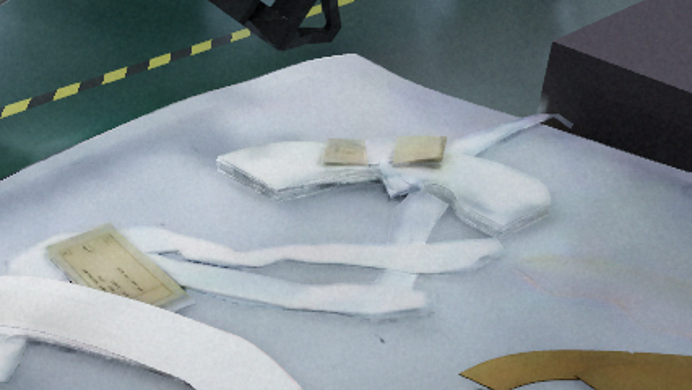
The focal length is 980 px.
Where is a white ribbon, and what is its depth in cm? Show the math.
Position in the image: (267, 293)
Endpoints: (165, 274), (434, 309)
Size in the image = sqrt((434 - 165)^2 + (309 - 274)^2) = 271 px
True size: about 18.3 cm
Depth = focal length * true size / size in the image = 980 * 18.3 / 271 = 66.2 cm
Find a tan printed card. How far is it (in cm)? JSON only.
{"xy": [112, 262], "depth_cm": 66.8}
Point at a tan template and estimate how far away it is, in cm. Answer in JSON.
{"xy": [609, 385], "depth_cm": 59.1}
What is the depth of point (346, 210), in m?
0.74
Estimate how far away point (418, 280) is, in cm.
67.3
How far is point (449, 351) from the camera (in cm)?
61.6
